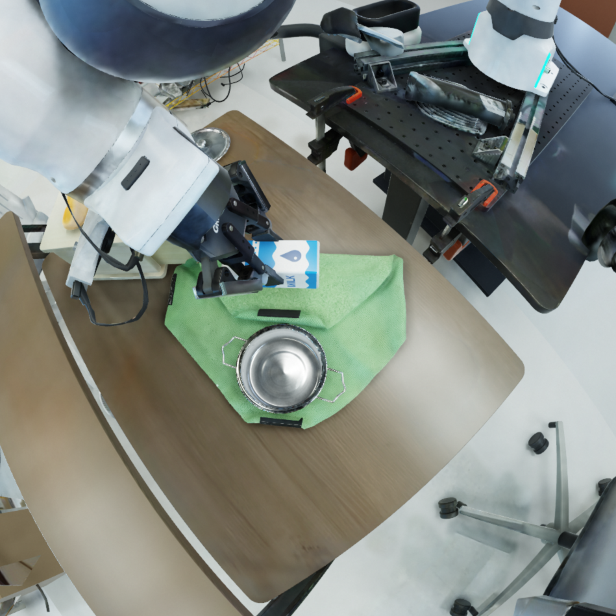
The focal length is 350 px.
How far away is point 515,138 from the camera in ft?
1.370

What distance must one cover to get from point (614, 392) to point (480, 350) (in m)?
1.240

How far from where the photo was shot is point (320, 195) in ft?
1.582

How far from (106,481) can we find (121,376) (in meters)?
0.186

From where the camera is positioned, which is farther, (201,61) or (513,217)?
(513,217)

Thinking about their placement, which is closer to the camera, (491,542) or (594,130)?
(594,130)

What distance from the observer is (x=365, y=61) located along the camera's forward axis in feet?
1.579

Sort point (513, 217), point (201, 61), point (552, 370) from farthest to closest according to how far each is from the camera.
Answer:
point (552, 370) → point (513, 217) → point (201, 61)

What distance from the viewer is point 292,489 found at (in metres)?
0.364

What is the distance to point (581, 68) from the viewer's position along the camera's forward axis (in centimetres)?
56.5

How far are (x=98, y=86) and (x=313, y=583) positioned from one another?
1.552 ft

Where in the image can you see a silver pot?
(267, 376)

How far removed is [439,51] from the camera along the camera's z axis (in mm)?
490

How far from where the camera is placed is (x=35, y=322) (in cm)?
30.6

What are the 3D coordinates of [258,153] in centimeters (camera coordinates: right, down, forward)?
(-7.5, -24.5, 51.5)

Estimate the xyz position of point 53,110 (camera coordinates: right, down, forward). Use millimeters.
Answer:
(-124, -101, 123)

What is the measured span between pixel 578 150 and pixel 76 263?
2.531 feet

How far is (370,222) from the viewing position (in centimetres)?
46.5

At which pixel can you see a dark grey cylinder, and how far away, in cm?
(496, 110), 43.3 cm
